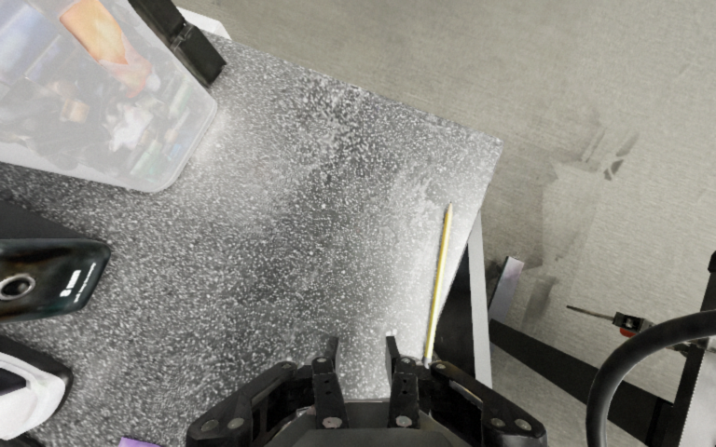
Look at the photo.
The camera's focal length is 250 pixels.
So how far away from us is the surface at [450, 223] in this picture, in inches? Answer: 10.9 in
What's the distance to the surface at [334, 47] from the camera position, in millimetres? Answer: 1286 mm
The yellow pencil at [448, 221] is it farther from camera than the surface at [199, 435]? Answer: Yes
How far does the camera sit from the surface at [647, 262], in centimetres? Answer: 109.1 cm
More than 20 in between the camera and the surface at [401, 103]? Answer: No
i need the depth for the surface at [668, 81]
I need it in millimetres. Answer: 1200 mm
